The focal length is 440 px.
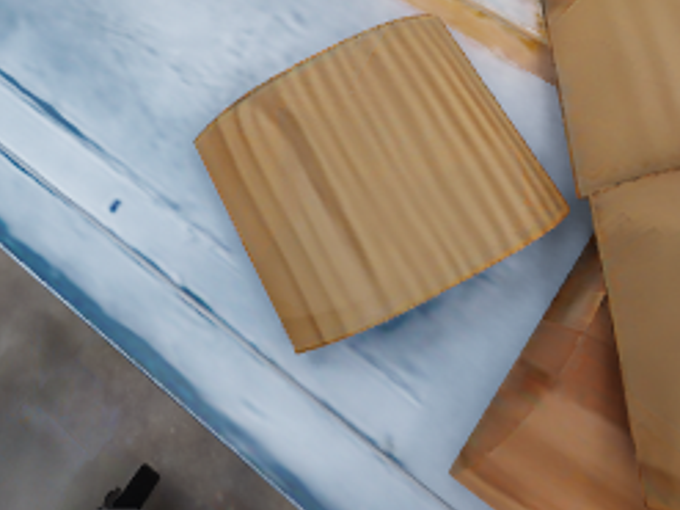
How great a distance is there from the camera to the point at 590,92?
18.5 cm

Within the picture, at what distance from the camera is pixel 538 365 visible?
0.19 m

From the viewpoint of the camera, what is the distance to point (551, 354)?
0.18 metres

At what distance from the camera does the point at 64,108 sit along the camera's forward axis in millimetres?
181

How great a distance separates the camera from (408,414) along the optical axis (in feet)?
0.64

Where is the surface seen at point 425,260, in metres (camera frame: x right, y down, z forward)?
(0.027, -0.001, 0.167)

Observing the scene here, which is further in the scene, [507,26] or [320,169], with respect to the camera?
[507,26]

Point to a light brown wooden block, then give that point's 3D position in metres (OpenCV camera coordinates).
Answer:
[375,144], at (0.011, -0.044, 0.165)

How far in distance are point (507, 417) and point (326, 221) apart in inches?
3.67

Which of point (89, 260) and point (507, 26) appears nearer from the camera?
point (89, 260)

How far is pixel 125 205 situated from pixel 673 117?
212mm

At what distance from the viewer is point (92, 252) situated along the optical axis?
183 millimetres

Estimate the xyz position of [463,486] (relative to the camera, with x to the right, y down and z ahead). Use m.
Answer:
(0.041, 0.082, 0.198)

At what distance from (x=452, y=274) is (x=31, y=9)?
234 mm

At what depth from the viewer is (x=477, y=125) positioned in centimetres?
17.7

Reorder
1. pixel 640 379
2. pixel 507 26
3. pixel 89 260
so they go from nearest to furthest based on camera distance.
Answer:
1. pixel 640 379
2. pixel 89 260
3. pixel 507 26

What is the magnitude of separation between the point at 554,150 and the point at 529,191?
0.04m

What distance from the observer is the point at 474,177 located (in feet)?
0.56
